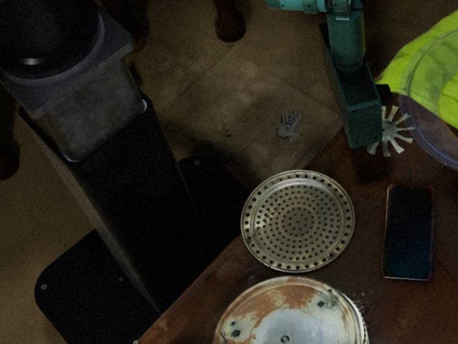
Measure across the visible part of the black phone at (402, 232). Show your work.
Real span ≈ 7.4 cm
Opposite edges: (383, 231), (434, 234)
Span in pixels = √((434 - 383)² + (234 - 231)²) = 51 px
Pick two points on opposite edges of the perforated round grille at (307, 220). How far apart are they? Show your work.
Real span ≈ 17.2 cm
Opposite edges: (241, 220), (354, 220)
Span in pixels = 354 - 241 = 113 px
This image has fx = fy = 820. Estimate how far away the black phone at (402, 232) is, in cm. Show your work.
Depth = focal length × real span / span in pixels = 820 × 7.4 / 51 = 119.0 cm
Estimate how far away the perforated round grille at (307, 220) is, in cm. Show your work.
Depth = focal length × real span / span in pixels = 820 × 17.2 / 113 = 124.8 cm
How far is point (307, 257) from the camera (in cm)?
121.1
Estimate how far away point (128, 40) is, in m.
0.970
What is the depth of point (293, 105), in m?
2.279
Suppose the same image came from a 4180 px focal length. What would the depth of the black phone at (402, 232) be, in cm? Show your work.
Depth = focal length × real span / span in pixels = 4180 × 7.4 / 51 = 606.5 cm
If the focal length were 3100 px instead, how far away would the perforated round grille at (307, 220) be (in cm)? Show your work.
Depth = focal length × real span / span in pixels = 3100 × 17.2 / 113 = 471.9 cm
